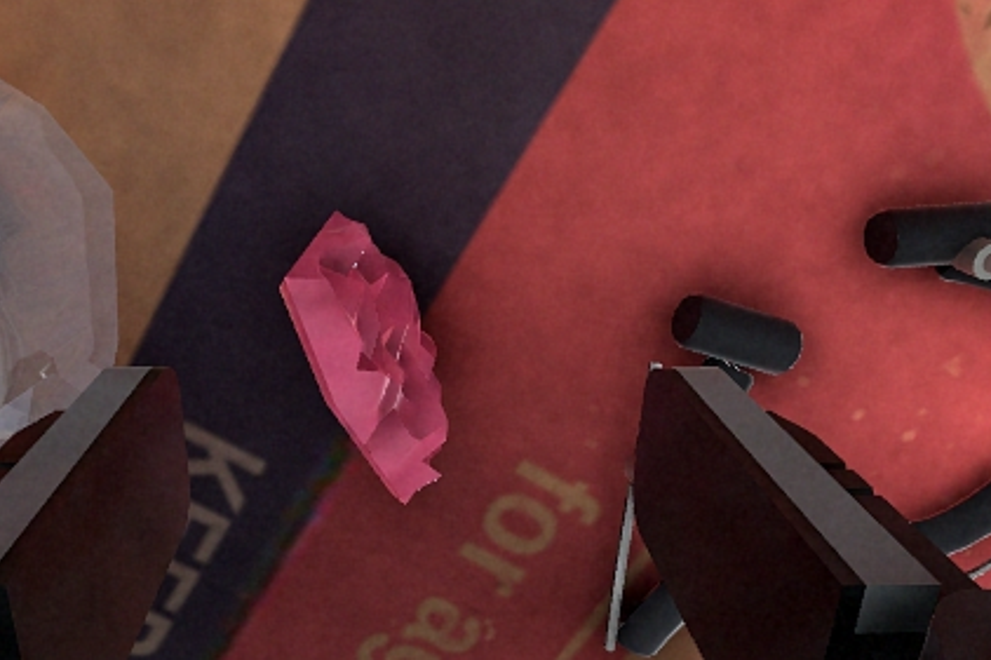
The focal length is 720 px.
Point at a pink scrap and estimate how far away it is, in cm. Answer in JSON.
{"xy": [348, 320], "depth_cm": 11.9}
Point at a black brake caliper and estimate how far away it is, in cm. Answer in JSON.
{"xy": [952, 240], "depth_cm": 14.7}
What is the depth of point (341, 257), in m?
0.128
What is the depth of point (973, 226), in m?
0.147
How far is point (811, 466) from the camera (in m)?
0.061
